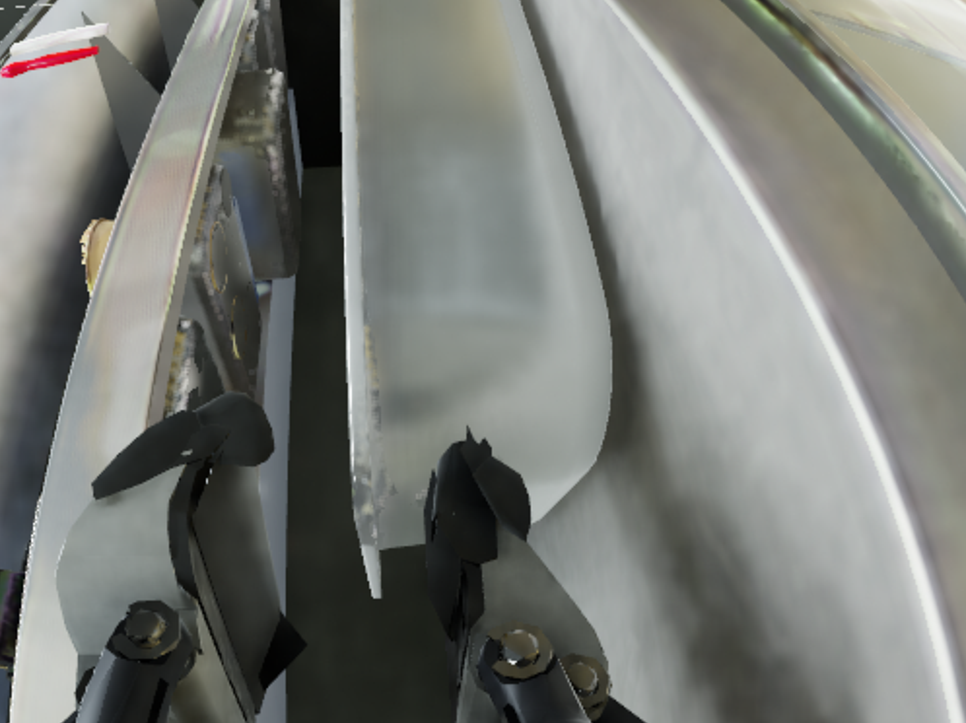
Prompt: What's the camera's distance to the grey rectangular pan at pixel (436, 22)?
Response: I'd say 7.4 in.

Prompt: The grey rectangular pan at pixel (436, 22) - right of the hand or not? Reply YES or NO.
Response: YES

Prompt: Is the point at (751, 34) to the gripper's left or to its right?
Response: The answer is right.

